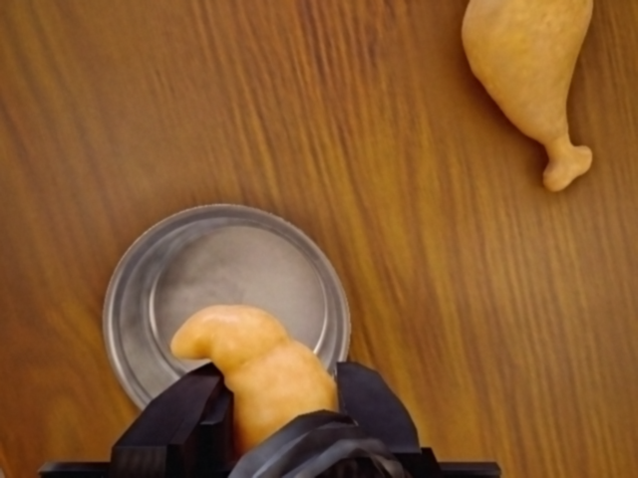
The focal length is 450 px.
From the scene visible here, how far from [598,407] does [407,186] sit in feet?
0.457

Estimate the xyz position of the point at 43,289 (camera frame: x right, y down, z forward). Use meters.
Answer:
(-0.129, 0.024, 0.212)

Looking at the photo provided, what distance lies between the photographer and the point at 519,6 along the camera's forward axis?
159 mm

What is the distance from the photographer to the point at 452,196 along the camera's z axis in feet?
0.670

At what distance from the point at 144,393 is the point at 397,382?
0.113 meters

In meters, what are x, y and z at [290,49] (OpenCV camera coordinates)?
(-0.012, -0.084, 0.199)

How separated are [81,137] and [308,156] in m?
0.103

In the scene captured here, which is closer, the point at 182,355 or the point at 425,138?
the point at 182,355

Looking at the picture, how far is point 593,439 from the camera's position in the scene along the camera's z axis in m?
0.216

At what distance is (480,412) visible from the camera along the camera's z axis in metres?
0.215

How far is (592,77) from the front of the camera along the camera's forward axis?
19.8 cm

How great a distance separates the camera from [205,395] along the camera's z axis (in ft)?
0.361

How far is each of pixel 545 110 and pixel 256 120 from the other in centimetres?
11.9

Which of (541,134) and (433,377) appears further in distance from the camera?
(433,377)

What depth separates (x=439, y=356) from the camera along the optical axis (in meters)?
0.212

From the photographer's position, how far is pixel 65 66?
7.90 inches

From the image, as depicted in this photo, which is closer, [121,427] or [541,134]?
[541,134]
